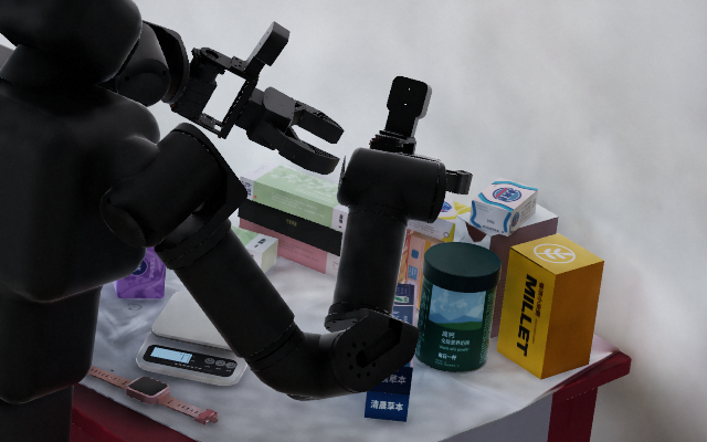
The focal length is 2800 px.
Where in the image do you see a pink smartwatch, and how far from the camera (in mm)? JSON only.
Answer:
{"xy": [151, 393], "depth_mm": 3610}

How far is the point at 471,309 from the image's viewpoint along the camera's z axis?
3.723 metres

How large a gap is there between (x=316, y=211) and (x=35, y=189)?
79.6cm

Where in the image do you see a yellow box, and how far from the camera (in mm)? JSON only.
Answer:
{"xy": [550, 317], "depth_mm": 3731}

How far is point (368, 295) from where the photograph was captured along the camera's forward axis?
3.387 metres

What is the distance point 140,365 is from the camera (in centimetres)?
368.7

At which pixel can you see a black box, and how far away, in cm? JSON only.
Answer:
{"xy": [278, 220], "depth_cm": 400.7}

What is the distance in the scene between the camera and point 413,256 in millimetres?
3894

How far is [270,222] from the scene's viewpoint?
13.183ft

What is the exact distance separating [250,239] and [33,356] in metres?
0.675

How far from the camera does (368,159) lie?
344.0 cm

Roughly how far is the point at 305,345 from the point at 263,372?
0.059 metres

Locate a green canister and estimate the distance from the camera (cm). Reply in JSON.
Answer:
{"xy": [464, 317], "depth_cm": 372.7}

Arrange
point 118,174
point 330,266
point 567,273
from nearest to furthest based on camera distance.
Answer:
point 118,174 < point 567,273 < point 330,266

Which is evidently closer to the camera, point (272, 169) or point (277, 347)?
point (277, 347)

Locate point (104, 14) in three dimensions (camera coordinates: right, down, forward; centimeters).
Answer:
(-29.5, -24.4, 331.0)

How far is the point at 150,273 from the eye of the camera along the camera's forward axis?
12.633 feet

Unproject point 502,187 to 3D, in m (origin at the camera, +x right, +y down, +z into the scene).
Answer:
(0.204, -0.046, 3.832)

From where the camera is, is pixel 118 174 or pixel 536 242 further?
pixel 536 242

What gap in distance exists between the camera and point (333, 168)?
3842 mm
